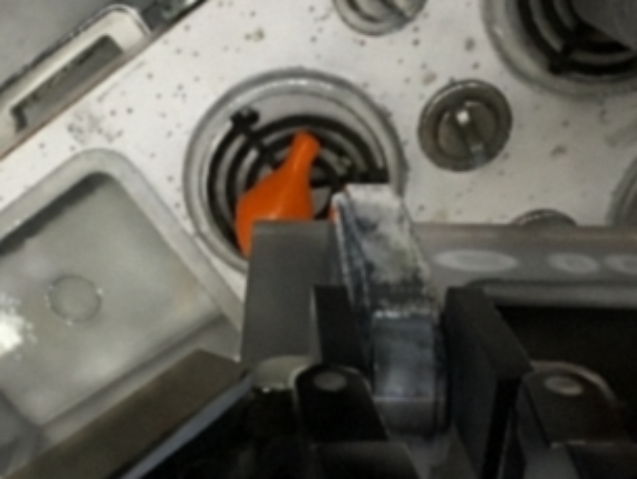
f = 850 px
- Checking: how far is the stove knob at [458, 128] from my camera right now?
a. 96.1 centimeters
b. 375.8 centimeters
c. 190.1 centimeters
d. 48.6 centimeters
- d
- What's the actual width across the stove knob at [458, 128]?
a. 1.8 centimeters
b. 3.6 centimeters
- b
